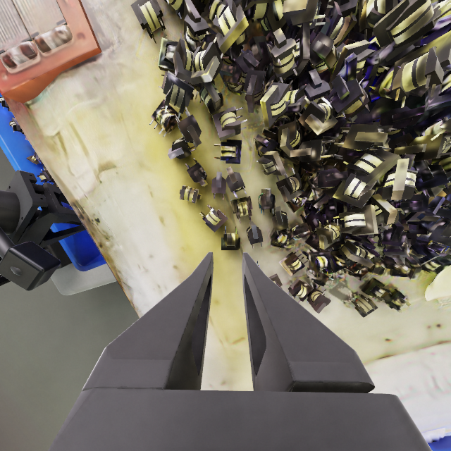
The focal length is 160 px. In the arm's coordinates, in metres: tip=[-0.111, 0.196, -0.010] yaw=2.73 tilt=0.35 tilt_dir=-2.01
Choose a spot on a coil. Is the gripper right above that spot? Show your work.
Coil: at (266, 204)
Where the gripper would land: (227, 247)
Error right in the picture ≈ 0.028 m
Error up in the picture ≈ 0.038 m
Picture right, in the arm's axes = (cos(yaw), sin(yaw)) = (cos(2.73), sin(2.73)) = (-0.916, 0.400)
Picture up, in the arm's axes = (-sin(yaw), cos(yaw)) = (-0.400, -0.916)
Move = error right × picture right + error up × picture up = 0.028 × (-0.916, 0.400) + 0.038 × (-0.400, -0.916) = (-0.041, -0.024) m
New position = tip + move = (-0.111, 0.196) + (-0.041, -0.024) = (-0.152, 0.172) m
Distance to move = √((-0.041)² + (-0.024)²) = 0.048 m
Lined up (within 0.02 m)? 0.048 ≥ 0.02, so no
